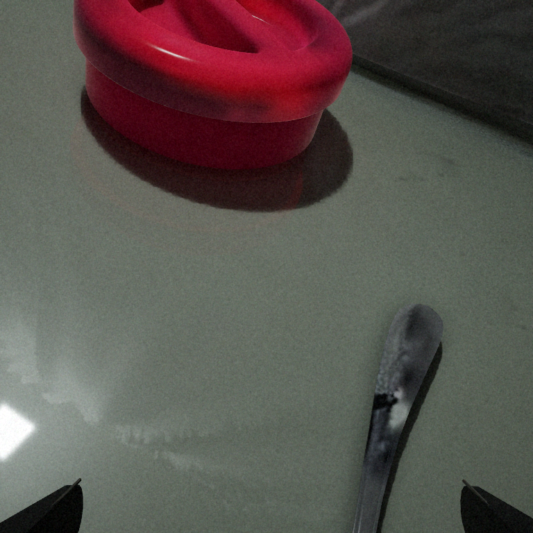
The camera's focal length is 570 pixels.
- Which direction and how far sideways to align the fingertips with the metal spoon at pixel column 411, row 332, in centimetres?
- 5.7 centimetres right
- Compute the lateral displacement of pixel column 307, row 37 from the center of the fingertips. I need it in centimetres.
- 2.1 centimetres right
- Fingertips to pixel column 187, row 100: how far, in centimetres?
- roughly 18.2 centimetres
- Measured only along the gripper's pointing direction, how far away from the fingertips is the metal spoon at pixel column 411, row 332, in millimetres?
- roughly 132 millimetres
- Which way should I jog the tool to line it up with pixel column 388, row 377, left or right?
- right
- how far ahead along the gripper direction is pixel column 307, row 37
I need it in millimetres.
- roughly 222 millimetres
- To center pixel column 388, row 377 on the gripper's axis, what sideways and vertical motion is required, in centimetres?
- 4.4 centimetres right; 2.0 centimetres down
